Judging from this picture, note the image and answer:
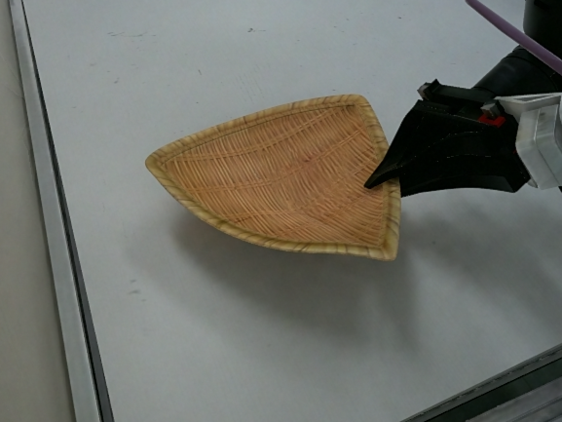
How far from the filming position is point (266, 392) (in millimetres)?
372

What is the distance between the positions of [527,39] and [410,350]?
0.778ft

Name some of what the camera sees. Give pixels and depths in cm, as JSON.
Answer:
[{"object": "tan wicker bowl", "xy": [300, 184], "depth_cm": 47.9}]

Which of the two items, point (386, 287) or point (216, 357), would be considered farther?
point (386, 287)

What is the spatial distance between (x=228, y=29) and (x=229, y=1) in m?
0.074

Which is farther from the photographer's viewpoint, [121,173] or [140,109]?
[140,109]

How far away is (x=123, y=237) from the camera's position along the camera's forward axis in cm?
45.9

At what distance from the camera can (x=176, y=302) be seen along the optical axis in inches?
16.44

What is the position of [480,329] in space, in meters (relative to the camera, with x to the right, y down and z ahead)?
(0.162, 0.096, 0.404)

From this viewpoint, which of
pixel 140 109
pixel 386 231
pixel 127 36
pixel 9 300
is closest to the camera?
pixel 9 300

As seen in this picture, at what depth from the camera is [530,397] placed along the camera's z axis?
1.350ft

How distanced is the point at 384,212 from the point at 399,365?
118 millimetres

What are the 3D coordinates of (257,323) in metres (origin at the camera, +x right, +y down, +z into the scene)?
(-0.019, 0.091, 0.406)

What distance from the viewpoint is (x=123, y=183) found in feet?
1.641

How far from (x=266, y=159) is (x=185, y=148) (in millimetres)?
80

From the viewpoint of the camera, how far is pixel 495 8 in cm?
71.4

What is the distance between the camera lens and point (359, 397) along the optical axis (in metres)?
0.370

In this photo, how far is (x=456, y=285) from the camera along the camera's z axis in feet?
1.409
